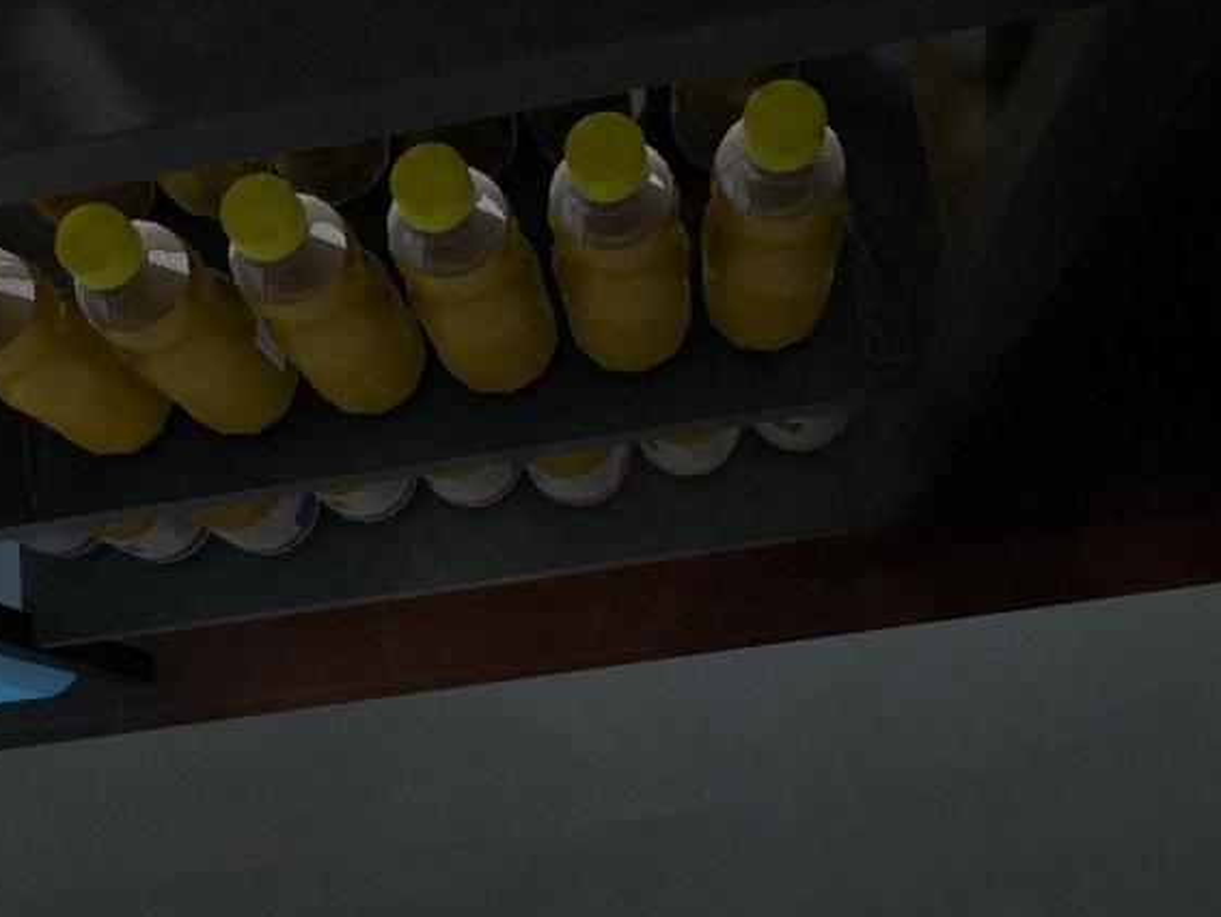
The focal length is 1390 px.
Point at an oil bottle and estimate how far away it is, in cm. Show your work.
Location: (182, 341)
Endpoints: (129, 360), (217, 272)
Size in the image = sqrt((217 - 129)^2 + (360 - 272)^2) = 124 px
True size: about 5.7 cm
Depth = focal length * true size / size in the image = 1390 * 5.7 / 124 = 63.9 cm
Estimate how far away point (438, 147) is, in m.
0.538
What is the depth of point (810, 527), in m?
1.034
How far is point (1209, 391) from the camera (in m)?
0.803
